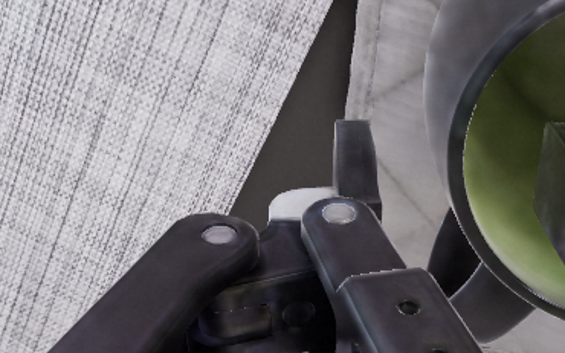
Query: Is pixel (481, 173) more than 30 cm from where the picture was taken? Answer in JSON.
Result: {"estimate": false}
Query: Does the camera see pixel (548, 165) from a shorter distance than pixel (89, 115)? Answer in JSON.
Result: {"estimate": true}
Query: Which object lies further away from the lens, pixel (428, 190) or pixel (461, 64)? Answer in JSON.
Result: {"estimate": "pixel (428, 190)"}
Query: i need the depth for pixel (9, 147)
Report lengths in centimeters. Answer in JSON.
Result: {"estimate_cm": 35.0}
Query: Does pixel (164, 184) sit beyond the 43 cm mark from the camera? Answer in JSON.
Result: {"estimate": false}
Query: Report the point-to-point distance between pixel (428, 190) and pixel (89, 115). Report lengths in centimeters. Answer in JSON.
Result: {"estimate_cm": 14.5}
